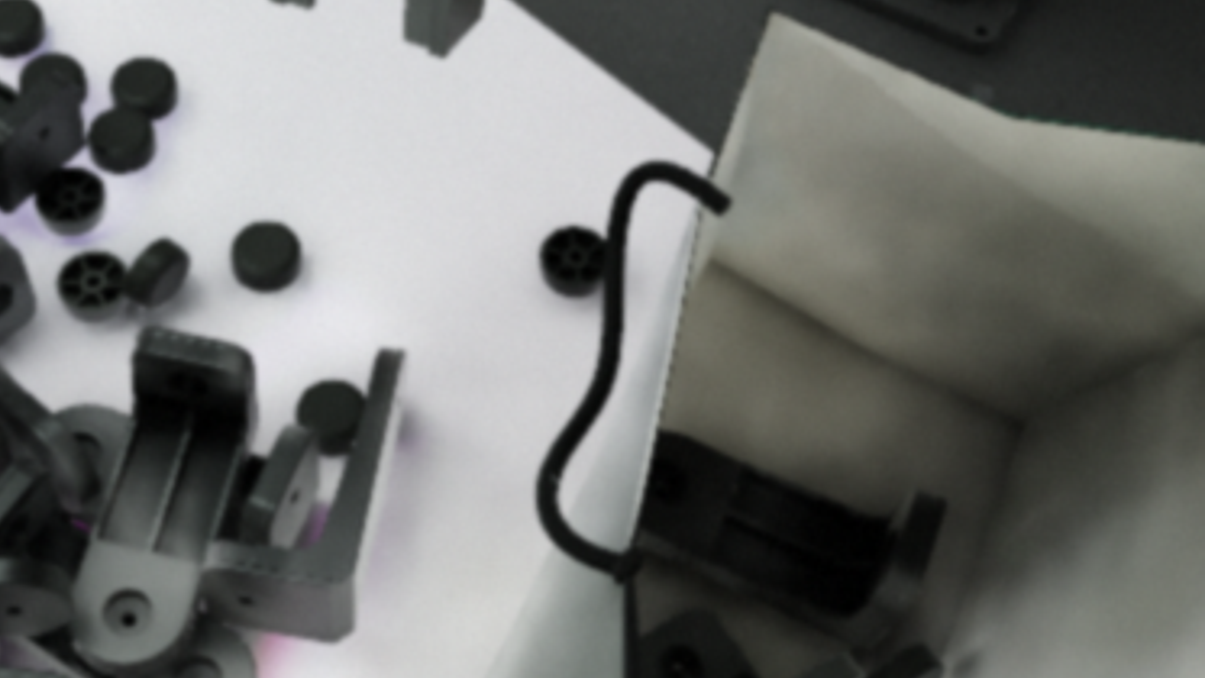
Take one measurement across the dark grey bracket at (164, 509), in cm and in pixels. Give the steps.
Actual size ≈ 9.4 cm
Edge pixels: (123, 677), (206, 339)
Size in the image = sqrt((206 - 123)^2 + (677 - 339)^2) = 348 px
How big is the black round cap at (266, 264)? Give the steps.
Actual size ≈ 2.4 cm
Edge pixels: (266, 219), (266, 293)
Size in the image = 293 - 219 = 74 px
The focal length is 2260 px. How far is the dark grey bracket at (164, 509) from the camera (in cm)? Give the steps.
Depth = focal length * actual size / size in the image = 2260 * 9.4 / 348 = 61.0 cm
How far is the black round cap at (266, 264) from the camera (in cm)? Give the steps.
Depth = focal length * actual size / size in the image = 2260 * 2.4 / 74 = 73.3 cm
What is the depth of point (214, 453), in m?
0.660
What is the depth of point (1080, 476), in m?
0.614
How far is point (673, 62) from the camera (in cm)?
119.3
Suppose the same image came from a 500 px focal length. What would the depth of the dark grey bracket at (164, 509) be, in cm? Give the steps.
Depth = focal length * actual size / size in the image = 500 * 9.4 / 348 = 13.5 cm
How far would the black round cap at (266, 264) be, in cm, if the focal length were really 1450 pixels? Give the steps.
Depth = focal length * actual size / size in the image = 1450 * 2.4 / 74 = 47.0 cm
